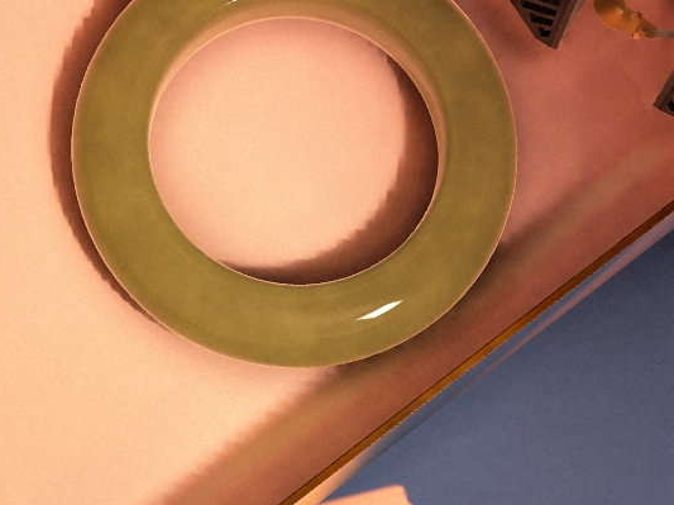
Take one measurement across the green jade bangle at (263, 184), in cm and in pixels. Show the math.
True size ≈ 8.2 cm
Edge pixels: (74, 184), (514, 184)
Size in pixels = 514 − 74 = 440 px
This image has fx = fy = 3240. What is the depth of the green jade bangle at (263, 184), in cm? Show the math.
Distance = focal length × true size / size in pixels = 3240 × 8.2 / 440 = 60.4 cm
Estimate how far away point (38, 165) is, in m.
0.615
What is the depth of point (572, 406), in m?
0.611
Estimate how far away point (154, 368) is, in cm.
60.7
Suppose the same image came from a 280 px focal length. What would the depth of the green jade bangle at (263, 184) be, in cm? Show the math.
Distance = focal length × true size / size in pixels = 280 × 8.2 / 440 = 5.2 cm
